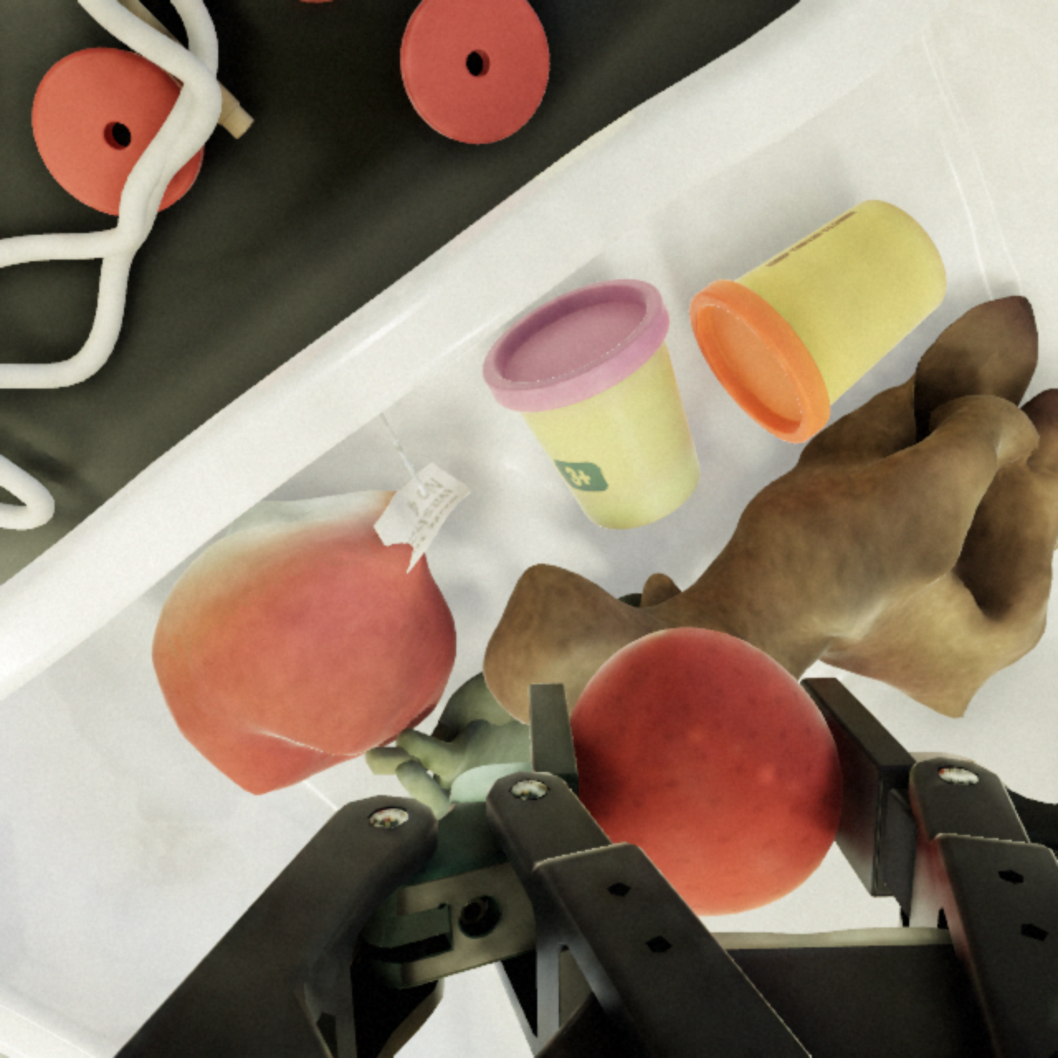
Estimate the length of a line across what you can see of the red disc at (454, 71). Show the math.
True size ≈ 3.7 cm
Edge pixels: (402, 71), (548, 71)
Size in pixels = 548 − 402 = 146 px
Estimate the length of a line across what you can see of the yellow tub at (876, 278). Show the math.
True size ≈ 3.9 cm
Edge pixels: (811, 231), (897, 342)
Size in pixels = √((897 − 811)² + (342 − 231)²) = 140 px
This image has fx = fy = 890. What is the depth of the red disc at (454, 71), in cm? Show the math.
Distance = focal length × true size / size in pixels = 890 × 3.7 / 146 = 22.6 cm
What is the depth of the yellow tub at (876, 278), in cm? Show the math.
Distance = focal length × true size / size in pixels = 890 × 3.9 / 140 = 24.8 cm
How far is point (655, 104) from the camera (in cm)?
15.6
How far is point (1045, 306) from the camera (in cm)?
28.3
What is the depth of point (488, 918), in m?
0.119
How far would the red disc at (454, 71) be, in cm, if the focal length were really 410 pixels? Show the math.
Distance = focal length × true size / size in pixels = 410 × 3.7 / 146 = 10.4 cm
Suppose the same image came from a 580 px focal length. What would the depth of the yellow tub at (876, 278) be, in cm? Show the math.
Distance = focal length × true size / size in pixels = 580 × 3.9 / 140 = 16.2 cm
